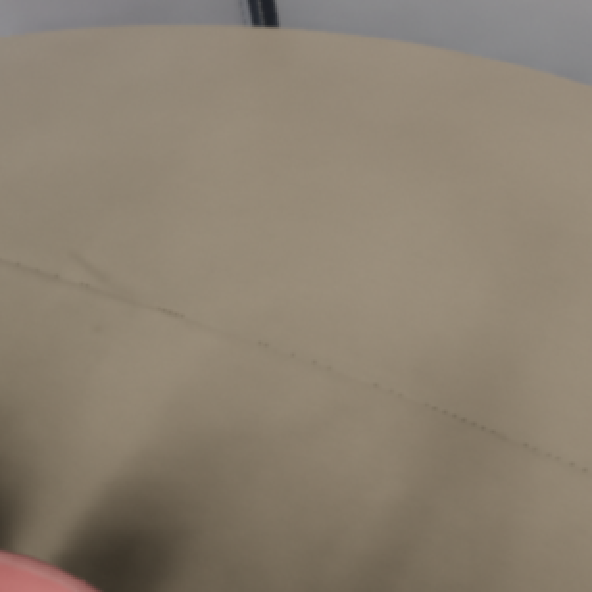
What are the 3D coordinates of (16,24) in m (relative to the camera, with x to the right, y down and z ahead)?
(-0.460, -0.507, 0.867)

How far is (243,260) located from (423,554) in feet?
0.649

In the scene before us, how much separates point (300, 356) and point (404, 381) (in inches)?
2.13

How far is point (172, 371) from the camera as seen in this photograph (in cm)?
29.2

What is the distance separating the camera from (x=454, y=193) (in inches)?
14.80

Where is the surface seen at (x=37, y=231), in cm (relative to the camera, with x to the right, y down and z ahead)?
(-18.4, -5.3, 39.0)

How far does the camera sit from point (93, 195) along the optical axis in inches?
16.20

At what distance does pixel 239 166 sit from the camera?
1.359 ft

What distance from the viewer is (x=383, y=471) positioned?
0.805 ft

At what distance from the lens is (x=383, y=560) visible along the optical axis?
0.218m

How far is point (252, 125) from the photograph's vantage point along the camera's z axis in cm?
45.3

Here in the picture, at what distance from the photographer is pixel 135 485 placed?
0.813ft

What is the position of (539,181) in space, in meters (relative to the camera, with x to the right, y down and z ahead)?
(0.171, -0.086, 0.383)

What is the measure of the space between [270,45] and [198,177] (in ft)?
0.801

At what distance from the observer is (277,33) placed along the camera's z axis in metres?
0.592

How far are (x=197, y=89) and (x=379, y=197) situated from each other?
23.4 centimetres
